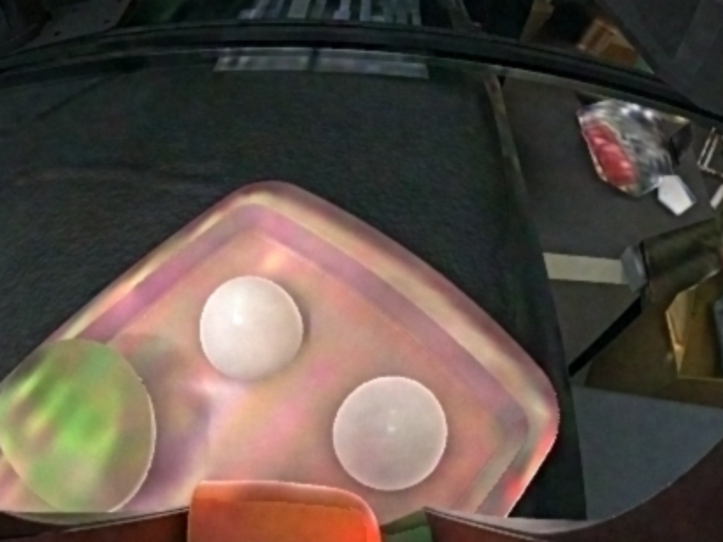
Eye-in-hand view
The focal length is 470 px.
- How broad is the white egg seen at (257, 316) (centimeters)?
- 3.3 cm
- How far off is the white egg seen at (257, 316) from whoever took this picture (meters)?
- 0.143 m
